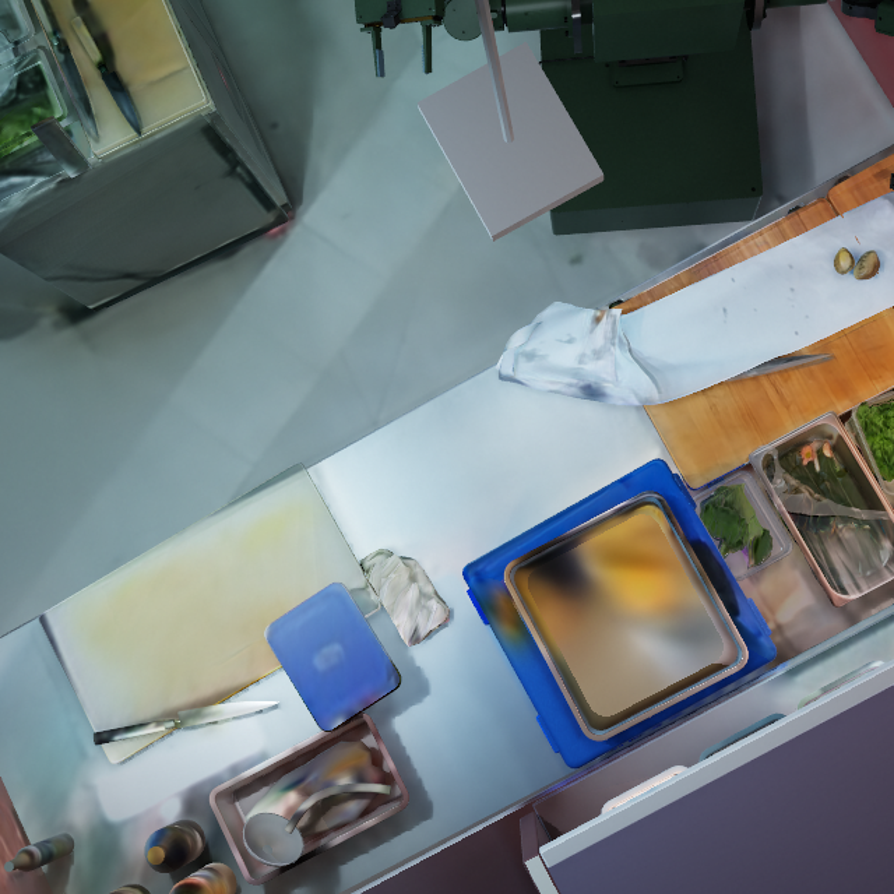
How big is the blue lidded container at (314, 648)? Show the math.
Physical size ≈ 23.0 cm
Edges: (299, 603), (365, 709)
Size in pixels = √((365 - 299)² + (709 - 603)²) = 125 px
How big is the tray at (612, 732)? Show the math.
Physical size ≈ 33.5 cm
Edges: (578, 525), (673, 705)
Size in pixels = √((673 - 578)² + (705 - 525)²) = 204 px
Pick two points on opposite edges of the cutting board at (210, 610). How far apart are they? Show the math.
Physical size ≈ 61.0 cm
Edges: (74, 691), (342, 533)
Size in pixels = √((342 - 74)² + (691 - 533)²) = 311 px
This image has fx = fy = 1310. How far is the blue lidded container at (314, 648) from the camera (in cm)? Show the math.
Depth = focal length · physical size / size in pixels = 1310 · 23.0 / 125 = 241.0 cm
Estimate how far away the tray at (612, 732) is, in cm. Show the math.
Depth = focal length · physical size / size in pixels = 1310 · 33.5 / 204 = 215.1 cm
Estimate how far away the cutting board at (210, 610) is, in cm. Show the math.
Depth = focal length · physical size / size in pixels = 1310 · 61.0 / 311 = 256.9 cm
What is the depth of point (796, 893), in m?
1.94
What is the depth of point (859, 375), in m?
2.43
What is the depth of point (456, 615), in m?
2.50
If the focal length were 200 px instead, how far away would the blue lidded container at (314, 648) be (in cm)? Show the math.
Depth = focal length · physical size / size in pixels = 200 · 23.0 / 125 = 36.8 cm
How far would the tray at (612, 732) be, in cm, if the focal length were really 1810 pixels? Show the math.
Depth = focal length · physical size / size in pixels = 1810 · 33.5 / 204 = 297.2 cm
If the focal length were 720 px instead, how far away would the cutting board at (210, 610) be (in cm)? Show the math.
Depth = focal length · physical size / size in pixels = 720 · 61.0 / 311 = 141.2 cm
